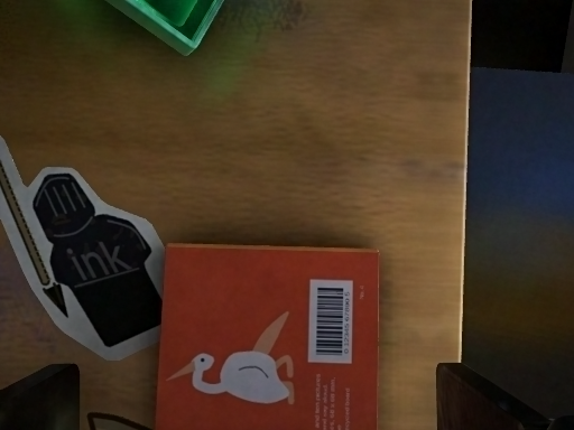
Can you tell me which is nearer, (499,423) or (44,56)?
(499,423)

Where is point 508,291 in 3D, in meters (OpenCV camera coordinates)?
(0.346, 0.120, 0.670)

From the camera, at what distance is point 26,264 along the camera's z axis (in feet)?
0.496

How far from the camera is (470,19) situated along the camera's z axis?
0.512 feet

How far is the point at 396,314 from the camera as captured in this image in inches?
5.91

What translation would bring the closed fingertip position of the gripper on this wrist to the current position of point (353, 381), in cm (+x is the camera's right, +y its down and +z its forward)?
(2.8, 0.6, 1.7)

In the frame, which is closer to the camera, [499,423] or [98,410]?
[499,423]

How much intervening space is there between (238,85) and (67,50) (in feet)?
0.207

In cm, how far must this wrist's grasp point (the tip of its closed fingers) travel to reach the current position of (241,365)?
2.0

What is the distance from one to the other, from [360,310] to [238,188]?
0.059m

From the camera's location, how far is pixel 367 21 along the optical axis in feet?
0.510

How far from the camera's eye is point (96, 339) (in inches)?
5.90

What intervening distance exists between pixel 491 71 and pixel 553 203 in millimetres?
232

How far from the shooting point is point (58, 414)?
3.67 inches

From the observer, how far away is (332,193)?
0.500 ft

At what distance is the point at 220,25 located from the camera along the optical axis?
15.6 centimetres

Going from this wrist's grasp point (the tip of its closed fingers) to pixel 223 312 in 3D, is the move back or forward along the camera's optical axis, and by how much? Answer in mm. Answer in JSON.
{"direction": "forward", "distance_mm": 20}

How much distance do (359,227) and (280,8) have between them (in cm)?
8.5

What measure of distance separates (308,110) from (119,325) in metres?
0.101

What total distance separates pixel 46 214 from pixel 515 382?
0.722 meters

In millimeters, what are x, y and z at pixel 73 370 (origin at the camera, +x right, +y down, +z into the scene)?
(-50, 36, 100)

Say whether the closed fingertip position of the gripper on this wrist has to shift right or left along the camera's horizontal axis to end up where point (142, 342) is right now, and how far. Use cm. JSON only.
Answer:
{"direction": "left", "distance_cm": 4.3}

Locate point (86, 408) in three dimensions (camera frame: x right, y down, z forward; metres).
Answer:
(-0.069, 0.067, 0.149)

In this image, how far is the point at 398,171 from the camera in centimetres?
15.3
